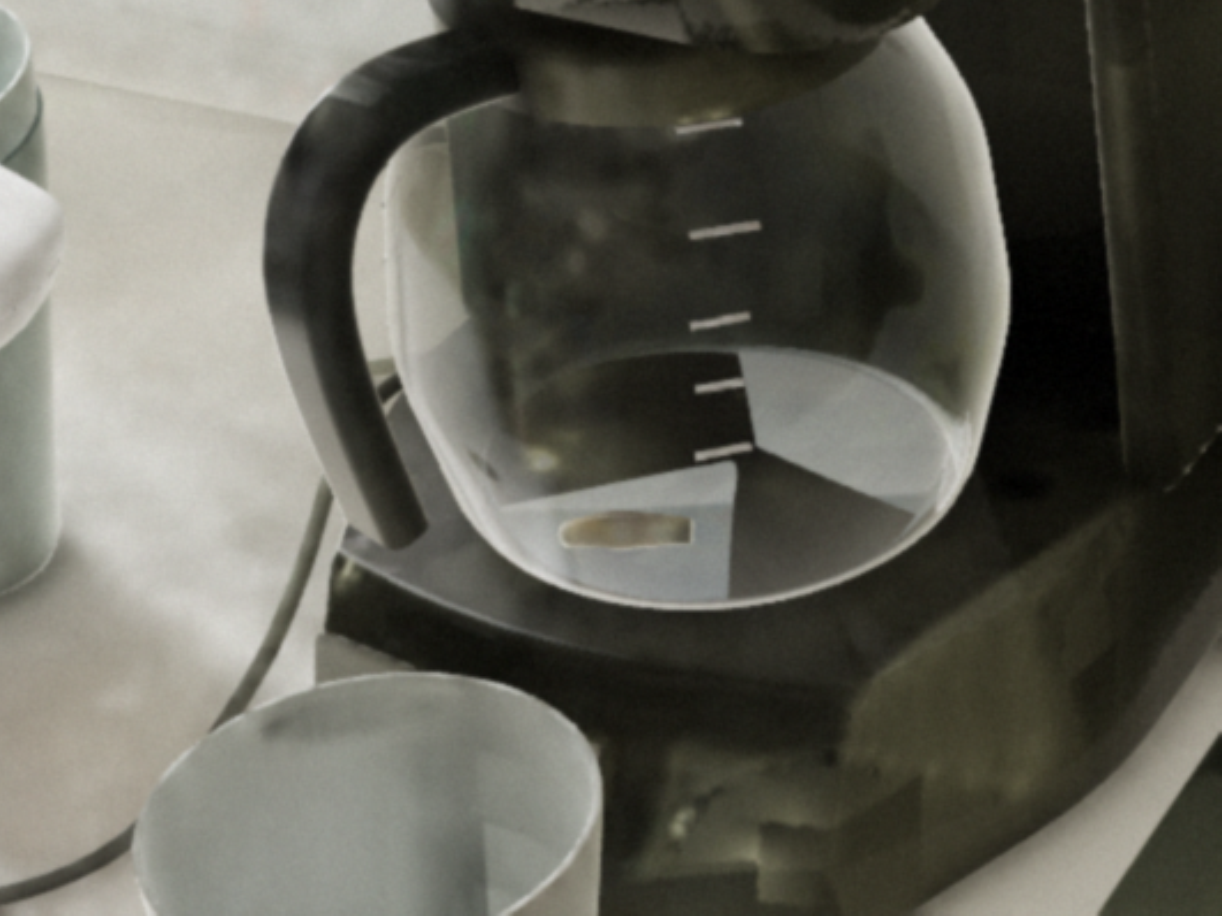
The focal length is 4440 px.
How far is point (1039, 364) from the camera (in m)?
1.083
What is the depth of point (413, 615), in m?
1.023
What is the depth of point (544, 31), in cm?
94.7
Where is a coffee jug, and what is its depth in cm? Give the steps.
Location: (666, 339)
Opposite edges: (262, 282), (1007, 325)
Apparent size = √((1007 - 262)² + (325 - 282)²) = 746 px
Actual size ≈ 17.2 cm
Distance from the camera = focal length · actual size / apparent size = 4440 · 17.2 / 746 = 102.4 cm
